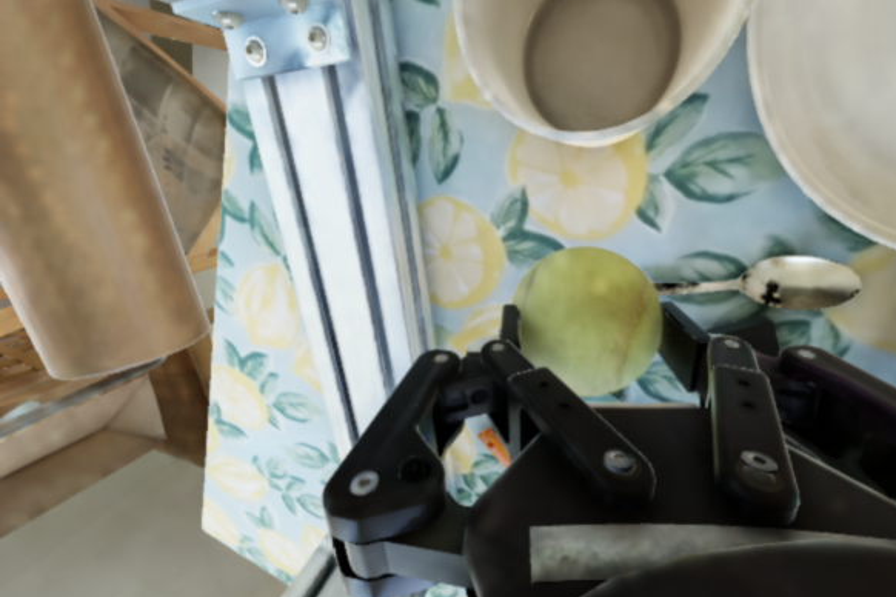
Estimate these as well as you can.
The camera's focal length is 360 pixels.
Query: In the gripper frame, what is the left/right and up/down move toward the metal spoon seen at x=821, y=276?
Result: 12.3 cm right; 1.4 cm up.
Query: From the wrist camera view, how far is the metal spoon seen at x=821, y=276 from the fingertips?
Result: About 12.7 cm.
